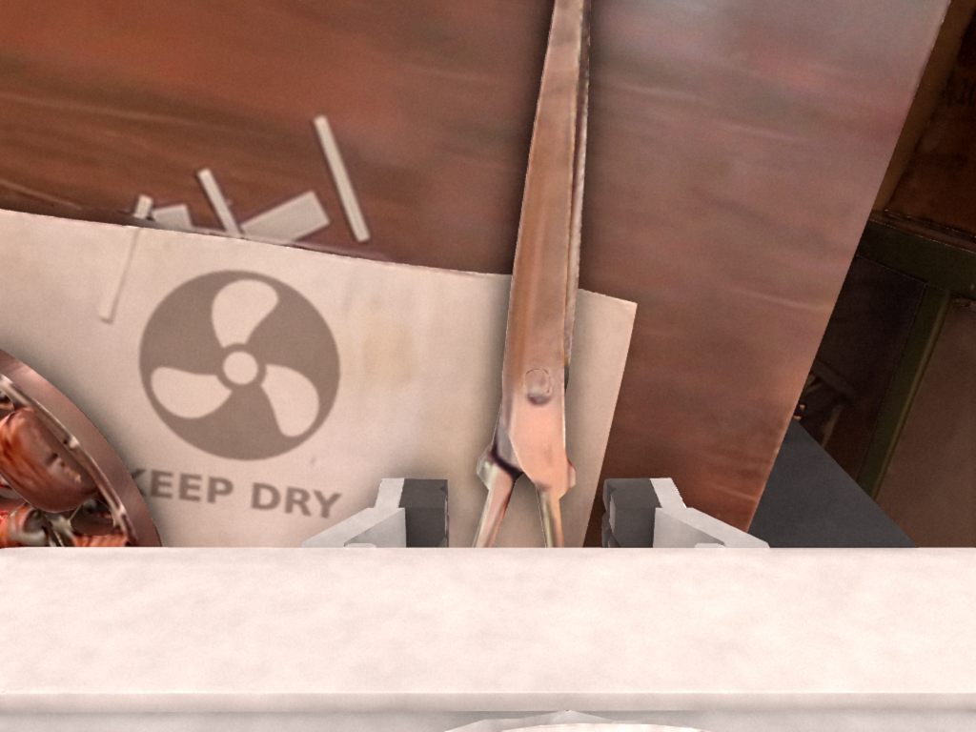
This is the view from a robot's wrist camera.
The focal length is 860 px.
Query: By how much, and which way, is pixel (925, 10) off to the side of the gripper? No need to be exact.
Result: I'd say 3 in to the right.
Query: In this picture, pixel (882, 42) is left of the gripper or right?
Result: Right for pixel (882, 42).
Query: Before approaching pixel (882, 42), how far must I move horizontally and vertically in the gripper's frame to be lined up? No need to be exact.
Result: The gripper should go 3 in to the right and 4 in up.
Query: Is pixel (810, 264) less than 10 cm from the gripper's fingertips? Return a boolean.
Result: True
